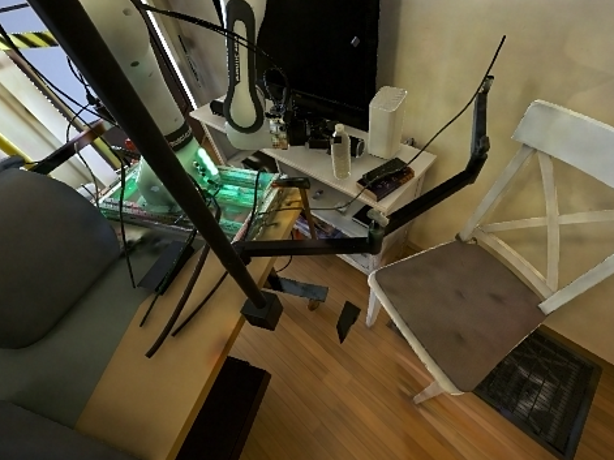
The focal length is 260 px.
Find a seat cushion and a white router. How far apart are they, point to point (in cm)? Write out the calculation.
Seat cushion: at (468, 312), depth ~ 79.1 cm
White router: at (381, 127), depth ~ 91.4 cm
Difference in the image plane ~ 68.1 cm
Depth difference = 91.4 - 79.1 = 12.3 cm
Distance = sqrt(difference in the image plane**2 + depth difference**2) = sqrt(68.1**2 + 12.3**2) = 69.2 cm
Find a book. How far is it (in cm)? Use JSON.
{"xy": [394, 185], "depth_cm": 89.2}
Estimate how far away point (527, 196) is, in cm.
90.7
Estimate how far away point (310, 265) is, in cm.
151.0
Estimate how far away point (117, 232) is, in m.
0.69
